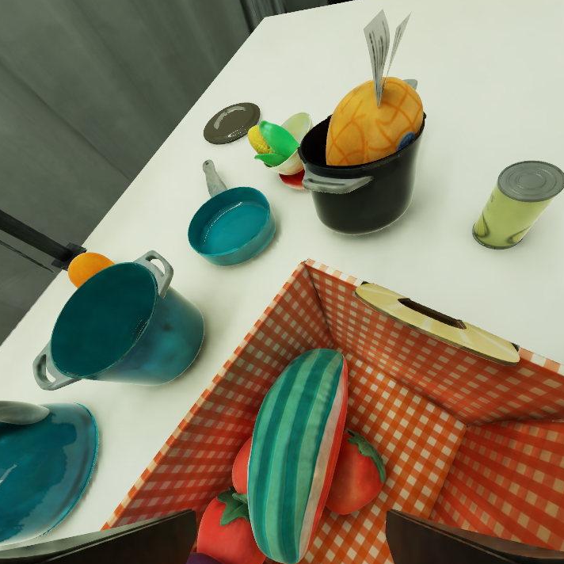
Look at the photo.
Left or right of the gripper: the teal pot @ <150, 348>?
Left
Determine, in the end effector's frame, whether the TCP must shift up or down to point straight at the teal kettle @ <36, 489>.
Down
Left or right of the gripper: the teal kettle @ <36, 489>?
Left
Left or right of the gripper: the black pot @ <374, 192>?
Right
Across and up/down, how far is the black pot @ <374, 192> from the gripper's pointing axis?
7.0 cm right; 16.3 cm up
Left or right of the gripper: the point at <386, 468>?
Right
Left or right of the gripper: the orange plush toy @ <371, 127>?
Right
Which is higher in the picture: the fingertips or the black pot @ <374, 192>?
The black pot @ <374, 192>
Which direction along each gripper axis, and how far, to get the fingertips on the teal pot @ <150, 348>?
12.8 cm left; 2.7 cm up; 12.9 cm forward
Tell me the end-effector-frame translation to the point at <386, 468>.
6.8 cm right; 5.3 cm down; 8.4 cm forward
